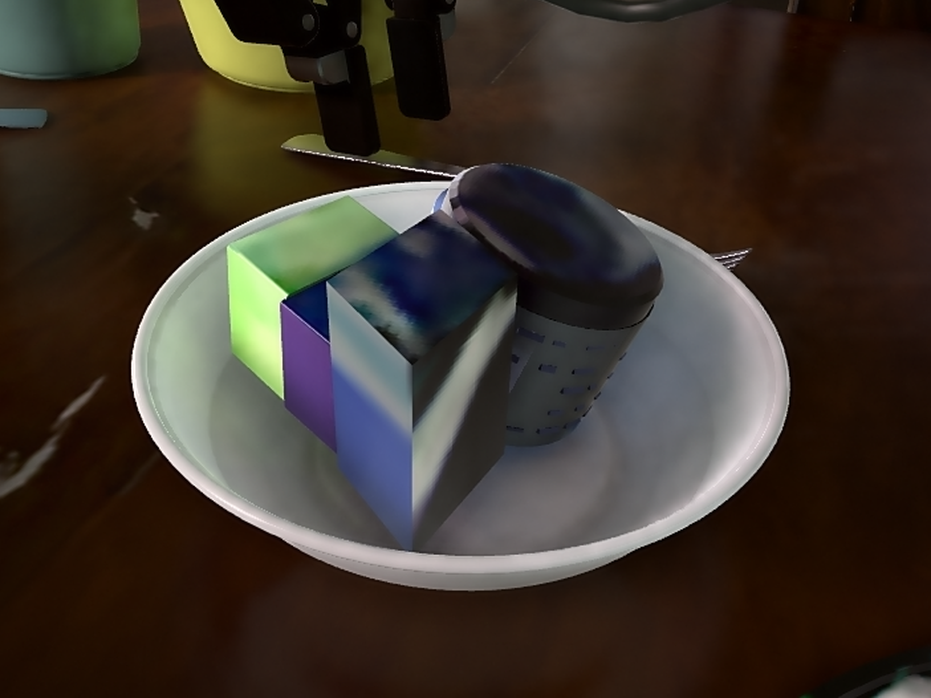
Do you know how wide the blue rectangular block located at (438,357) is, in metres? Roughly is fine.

Roughly 0.03 m.

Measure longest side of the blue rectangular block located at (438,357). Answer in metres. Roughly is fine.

Roughly 0.06 m.

